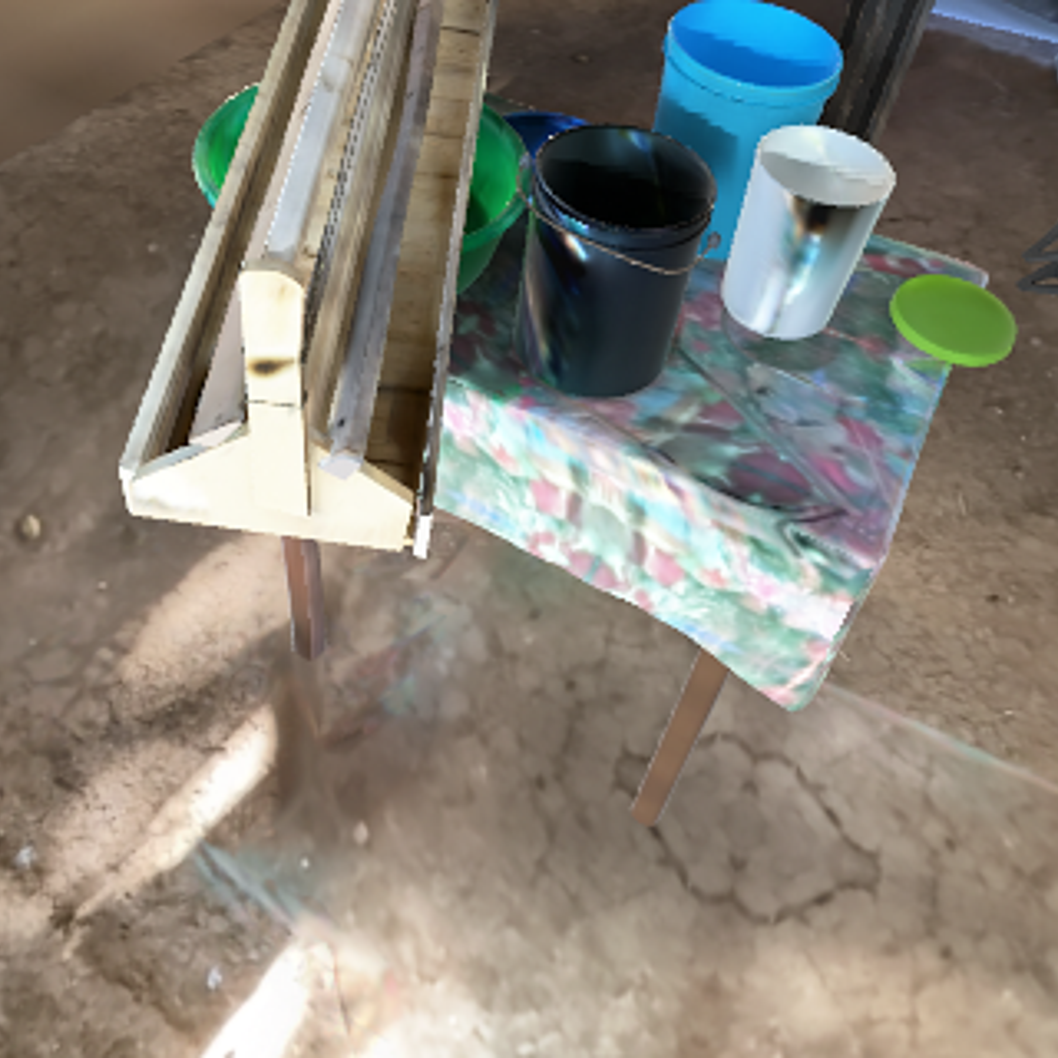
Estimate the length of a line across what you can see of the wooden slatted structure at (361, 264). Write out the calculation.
Real span ≈ 21.4 cm
Opposite edges: (202, 242), (455, 278)
Apparent span = sqrt((455 - 202)^2 + (278 - 242)^2) = 256 px
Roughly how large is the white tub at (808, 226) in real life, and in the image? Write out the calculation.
Real span ≈ 20.9 cm
Opposite edges: (749, 326), (841, 132)
Apparent span = sqrt((841 - 749)^2 + (326 - 132)^2) = 215 px
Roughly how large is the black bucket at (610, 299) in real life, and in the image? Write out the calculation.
Real span ≈ 24.9 cm
Opposite edges: (612, 396), (622, 126)
Apparent span = sqrt((622 - 612)^2 + (396 - 126)^2) = 270 px
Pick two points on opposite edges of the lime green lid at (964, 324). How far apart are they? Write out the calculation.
Real span ≈ 13.5 cm
Opposite edges: (896, 291), (1011, 348)
Apparent span = sqrt((1011 - 896)^2 + (348 - 291)^2) = 128 px
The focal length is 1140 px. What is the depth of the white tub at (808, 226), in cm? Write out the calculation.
Distance from the camera = focal length * real span / apparent span = 1140 * 20.9 / 215 = 110.8 cm
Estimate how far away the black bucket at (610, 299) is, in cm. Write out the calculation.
Distance from the camera = focal length * real span / apparent span = 1140 * 24.9 / 270 = 105.1 cm
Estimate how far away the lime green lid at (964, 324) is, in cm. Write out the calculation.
Distance from the camera = focal length * real span / apparent span = 1140 * 13.5 / 128 = 120.2 cm
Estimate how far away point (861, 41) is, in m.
1.627
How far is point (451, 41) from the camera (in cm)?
127.6
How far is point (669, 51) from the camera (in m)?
1.156
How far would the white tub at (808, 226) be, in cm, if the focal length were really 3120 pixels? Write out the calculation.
Distance from the camera = focal length * real span / apparent span = 3120 * 20.9 / 215 = 303.3 cm
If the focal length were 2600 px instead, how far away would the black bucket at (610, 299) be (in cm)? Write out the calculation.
Distance from the camera = focal length * real span / apparent span = 2600 * 24.9 / 270 = 239.8 cm
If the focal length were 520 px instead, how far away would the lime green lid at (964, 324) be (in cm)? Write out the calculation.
Distance from the camera = focal length * real span / apparent span = 520 * 13.5 / 128 = 54.8 cm
